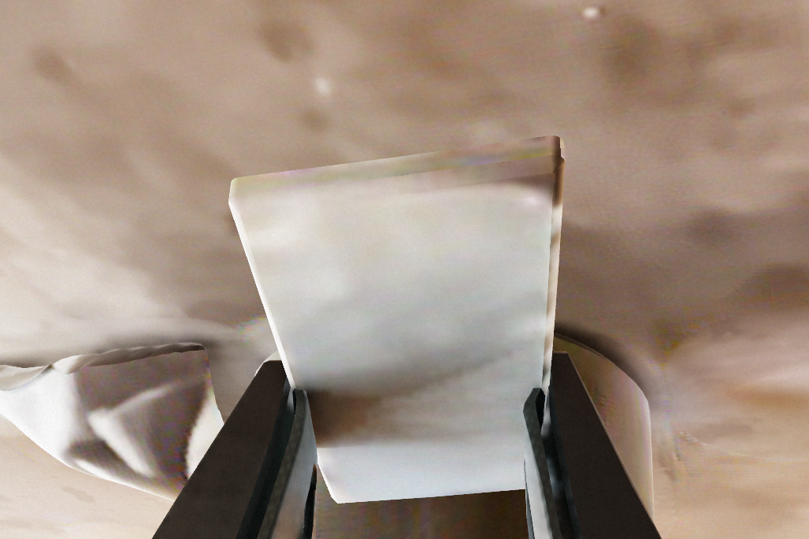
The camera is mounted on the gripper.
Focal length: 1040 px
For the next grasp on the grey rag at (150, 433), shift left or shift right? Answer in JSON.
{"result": "left"}
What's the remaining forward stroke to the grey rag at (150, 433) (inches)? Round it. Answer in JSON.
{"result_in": 4}
